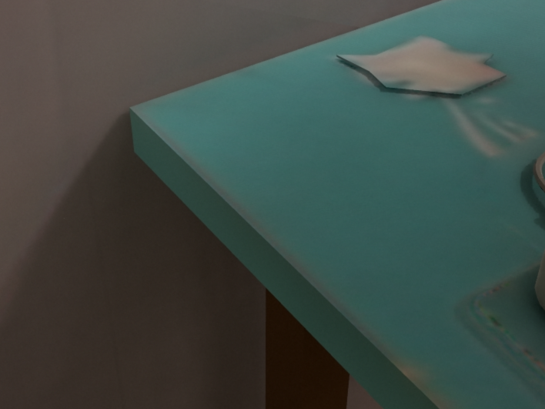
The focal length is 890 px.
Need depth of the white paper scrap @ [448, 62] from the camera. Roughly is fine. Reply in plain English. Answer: As far as I can tell, the white paper scrap @ [448, 62] is 44 cm from the camera.
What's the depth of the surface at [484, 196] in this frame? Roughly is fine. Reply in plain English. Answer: The surface at [484, 196] sits 36 cm from the camera.
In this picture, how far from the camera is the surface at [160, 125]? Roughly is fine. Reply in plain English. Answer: The range from the camera to the surface at [160, 125] is 40 cm.
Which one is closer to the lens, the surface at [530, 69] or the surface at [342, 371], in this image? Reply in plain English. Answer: In this photo, of the surface at [530, 69] and the surface at [342, 371], the one closer to the camera is the surface at [530, 69].
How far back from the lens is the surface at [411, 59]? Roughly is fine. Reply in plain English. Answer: The camera depth at the surface at [411, 59] is 44 cm.
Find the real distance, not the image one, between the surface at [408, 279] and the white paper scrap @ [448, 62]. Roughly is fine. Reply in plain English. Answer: Straight-line distance, the surface at [408, 279] to the white paper scrap @ [448, 62]: 16 cm.
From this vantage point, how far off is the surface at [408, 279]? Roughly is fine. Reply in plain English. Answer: The depth of the surface at [408, 279] is 32 cm.
